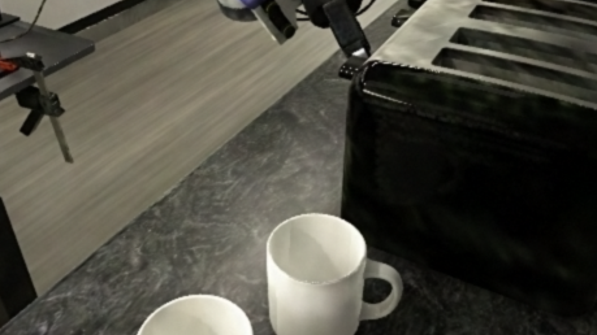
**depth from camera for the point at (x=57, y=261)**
about 1777 millimetres

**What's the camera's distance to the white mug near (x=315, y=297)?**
about 442 millimetres

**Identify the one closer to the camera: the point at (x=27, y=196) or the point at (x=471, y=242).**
the point at (x=471, y=242)

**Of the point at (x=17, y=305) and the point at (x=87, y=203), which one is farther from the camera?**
the point at (x=87, y=203)

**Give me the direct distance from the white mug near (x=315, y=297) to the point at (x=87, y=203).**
about 1704 millimetres

